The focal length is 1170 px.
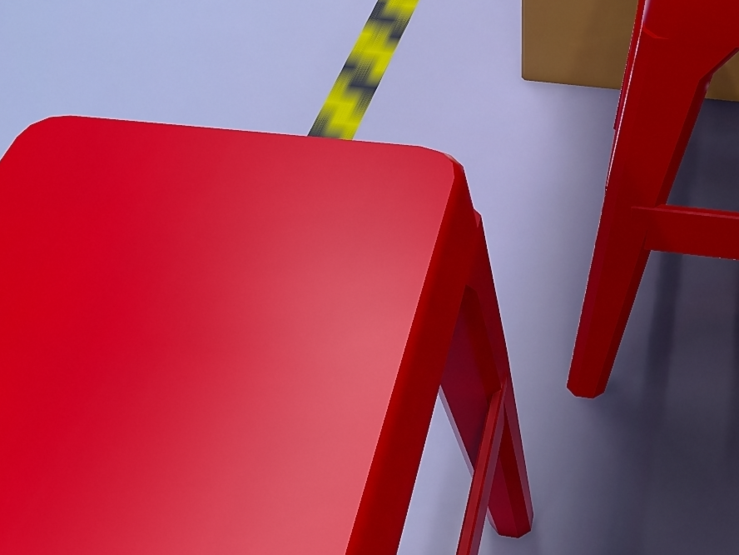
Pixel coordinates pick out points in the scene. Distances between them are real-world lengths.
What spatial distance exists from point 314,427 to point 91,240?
188 millimetres

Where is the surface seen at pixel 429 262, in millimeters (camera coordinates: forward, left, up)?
(610, -31, 8)

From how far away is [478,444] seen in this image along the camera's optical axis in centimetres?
84.7

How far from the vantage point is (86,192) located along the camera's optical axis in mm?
674

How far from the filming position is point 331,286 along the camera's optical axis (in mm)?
603

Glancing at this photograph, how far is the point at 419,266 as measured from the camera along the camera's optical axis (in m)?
0.609

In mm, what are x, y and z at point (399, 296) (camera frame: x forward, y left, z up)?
(594, -15, -10)

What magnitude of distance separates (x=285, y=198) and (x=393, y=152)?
0.070m

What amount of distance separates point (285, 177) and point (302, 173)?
0.010 m

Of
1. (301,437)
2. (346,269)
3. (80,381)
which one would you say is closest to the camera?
(301,437)

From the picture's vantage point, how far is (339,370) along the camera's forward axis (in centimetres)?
56.3

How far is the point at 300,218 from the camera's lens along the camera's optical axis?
642 millimetres

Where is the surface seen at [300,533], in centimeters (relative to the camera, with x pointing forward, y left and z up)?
(49.9, 3.0, -11.0)

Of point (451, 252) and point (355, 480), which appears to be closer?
point (355, 480)

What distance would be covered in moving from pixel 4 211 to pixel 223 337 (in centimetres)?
17.2

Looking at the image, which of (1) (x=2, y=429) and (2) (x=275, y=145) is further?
(2) (x=275, y=145)

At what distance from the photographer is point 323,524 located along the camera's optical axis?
0.501 metres

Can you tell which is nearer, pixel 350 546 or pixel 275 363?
pixel 350 546

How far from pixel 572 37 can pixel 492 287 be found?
2.225ft

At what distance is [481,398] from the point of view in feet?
2.602

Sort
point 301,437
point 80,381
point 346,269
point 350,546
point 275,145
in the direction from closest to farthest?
point 350,546 < point 301,437 < point 80,381 < point 346,269 < point 275,145

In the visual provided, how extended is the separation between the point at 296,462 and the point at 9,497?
130mm

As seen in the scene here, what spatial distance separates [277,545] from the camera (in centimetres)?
49.6
